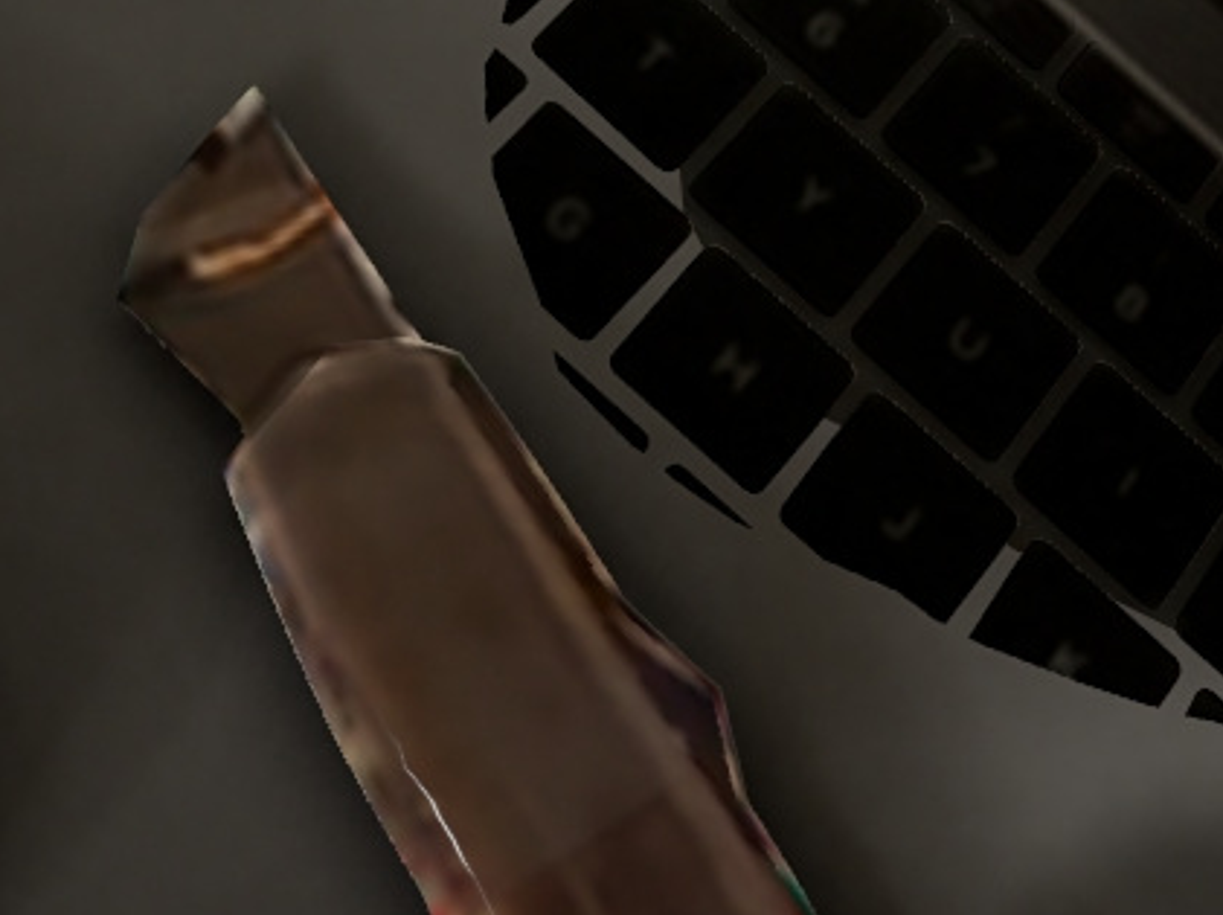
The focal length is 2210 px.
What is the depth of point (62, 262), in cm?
17.1
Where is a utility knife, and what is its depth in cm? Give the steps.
Pixel: (533, 750)
Edges: (305, 675), (583, 536)
Apparent span = sqrt((583 - 305)**2 + (675 - 536)**2) = 311 px
Real span ~ 2.3 cm
Depth = focal length * real span / apparent span = 2210 * 2.3 / 311 = 16.3 cm
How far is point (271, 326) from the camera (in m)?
0.168
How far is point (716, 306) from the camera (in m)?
0.189
